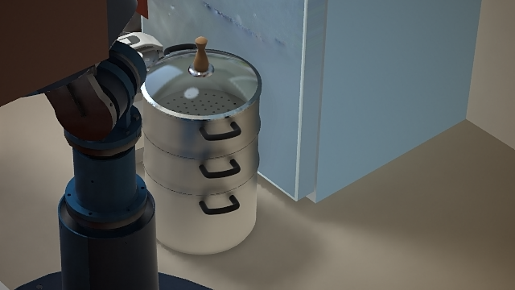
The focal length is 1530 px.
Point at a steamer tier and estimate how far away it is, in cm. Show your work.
Position in the image: (236, 167)
Endpoints: (143, 161), (258, 161)
Apparent size = 258 − 143 = 115 px
Actual size ≈ 25.3 cm
Depth = focal length × actual size / apparent size = 1530 × 25.3 / 115 = 336.6 cm
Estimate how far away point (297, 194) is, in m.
3.49
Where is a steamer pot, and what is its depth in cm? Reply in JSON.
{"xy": [231, 216], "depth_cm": 335.4}
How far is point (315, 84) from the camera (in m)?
3.33
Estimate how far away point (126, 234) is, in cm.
250.3
